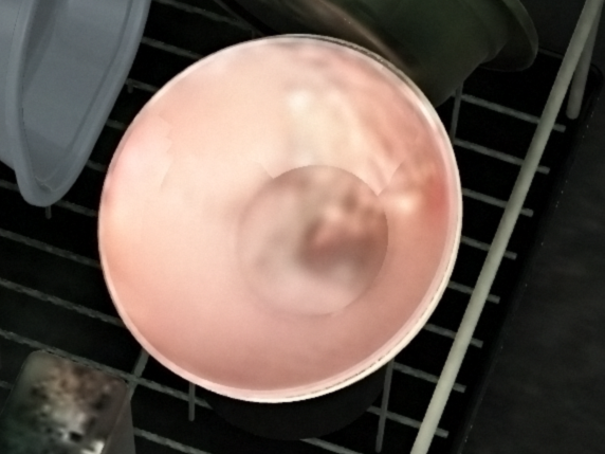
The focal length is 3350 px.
1. Depth reading at the dish rack at pixel column 590, row 13? Use a full sentence.
From where the picture was taken, the dish rack at pixel column 590, row 13 is about 1.40 meters away.
2. Across, is the pink bowl at pixel column 350, row 209 bigger than 0.2 meters? Yes or no?
no
3. Compute the depth of the pink bowl at pixel column 350, row 209 in camera coordinates. Use a full sentence.
Seen from the camera, the pink bowl at pixel column 350, row 209 lies at a depth of 1.37 meters.
